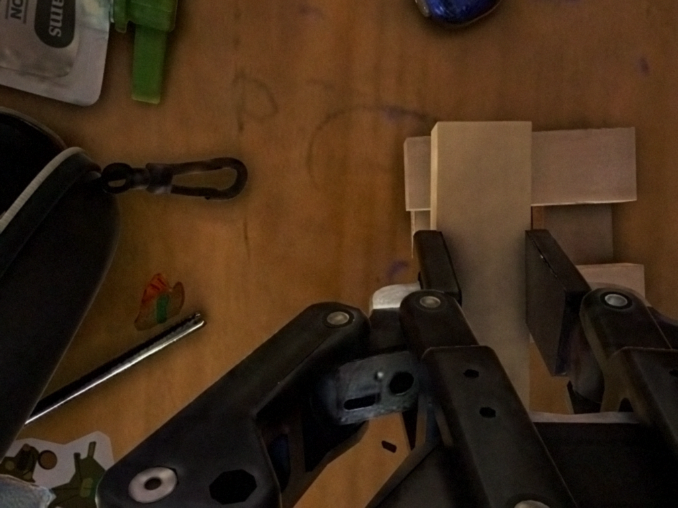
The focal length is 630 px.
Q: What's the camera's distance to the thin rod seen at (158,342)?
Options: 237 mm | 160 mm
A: 237 mm
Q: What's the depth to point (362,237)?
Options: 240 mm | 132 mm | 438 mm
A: 240 mm
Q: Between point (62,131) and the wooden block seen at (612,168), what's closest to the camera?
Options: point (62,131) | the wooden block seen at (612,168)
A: the wooden block seen at (612,168)
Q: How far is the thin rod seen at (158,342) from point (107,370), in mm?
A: 21 mm.
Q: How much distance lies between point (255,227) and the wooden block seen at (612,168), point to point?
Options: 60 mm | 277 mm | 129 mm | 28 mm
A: 129 mm
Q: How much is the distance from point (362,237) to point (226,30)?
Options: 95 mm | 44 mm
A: 95 mm
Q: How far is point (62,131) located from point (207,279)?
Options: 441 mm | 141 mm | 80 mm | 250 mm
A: 80 mm
